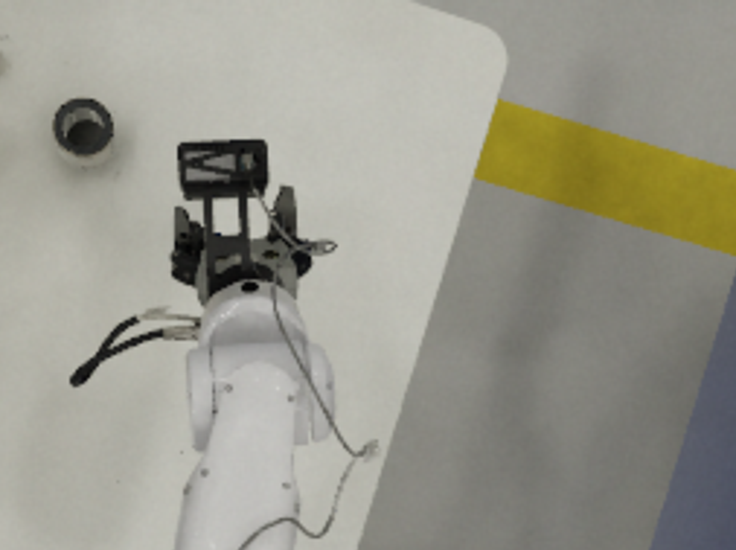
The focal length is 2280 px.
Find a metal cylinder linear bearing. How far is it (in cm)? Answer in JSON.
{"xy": [77, 155], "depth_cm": 195.8}
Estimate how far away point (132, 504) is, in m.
2.020
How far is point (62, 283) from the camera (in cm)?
202.2
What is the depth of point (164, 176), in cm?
203.7
